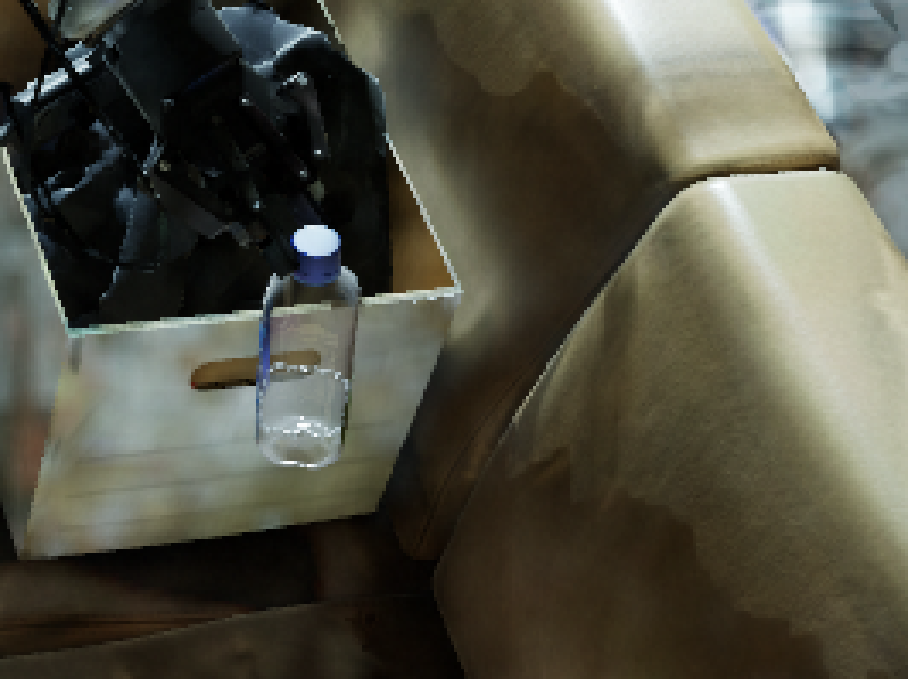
I need the width of the bottle near (x=319, y=424).
Around 0.06 m.
How far into the scene is the bottle near (x=319, y=424), counting from the camera?
Around 1.50 m.
